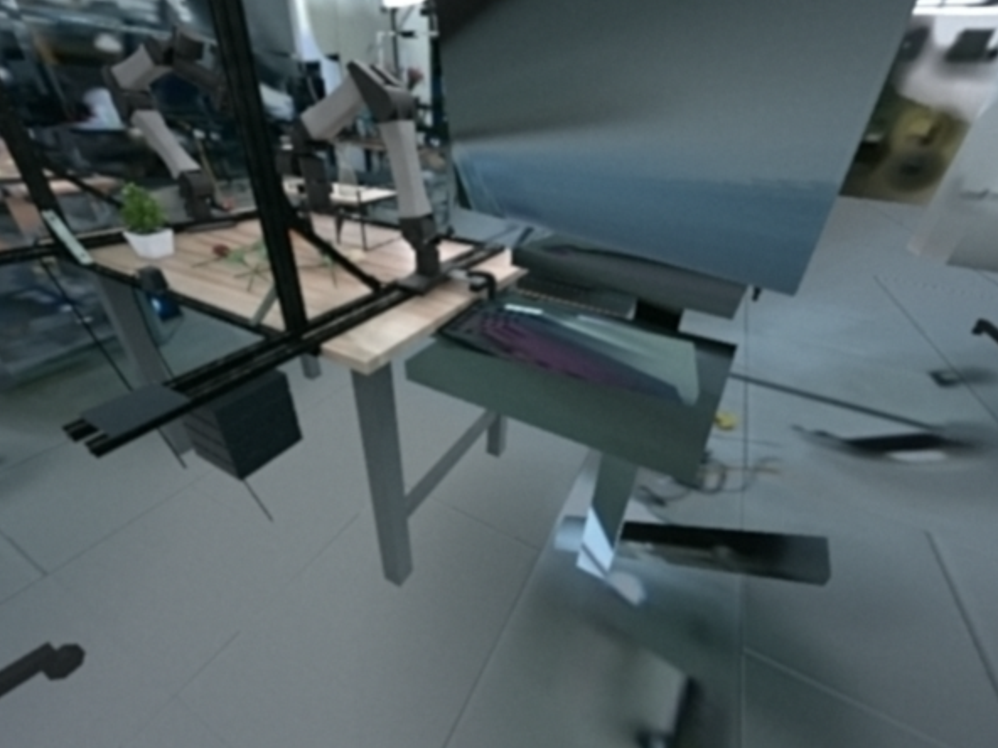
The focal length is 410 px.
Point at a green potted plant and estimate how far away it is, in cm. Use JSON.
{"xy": [135, 219], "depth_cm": 108.7}
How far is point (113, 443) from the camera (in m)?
0.52
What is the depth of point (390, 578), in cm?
120.4
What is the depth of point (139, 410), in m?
0.56
